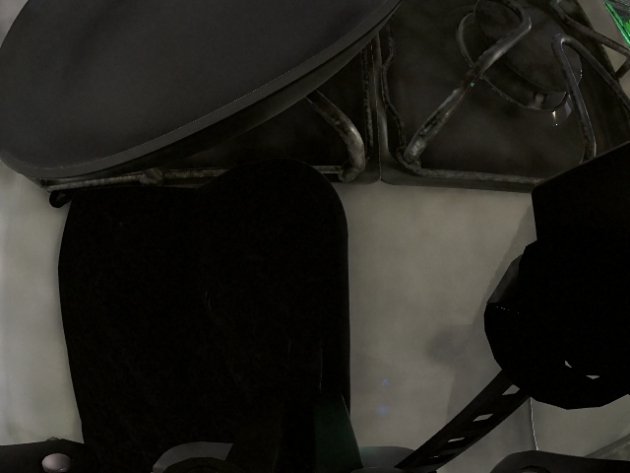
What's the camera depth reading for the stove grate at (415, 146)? 12.3 centimetres.
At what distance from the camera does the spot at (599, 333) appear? 1.5 centimetres.
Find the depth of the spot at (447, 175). 14.0 centimetres.
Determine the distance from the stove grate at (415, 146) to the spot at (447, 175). 2.8 centimetres.
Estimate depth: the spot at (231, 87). 11.2 centimetres.
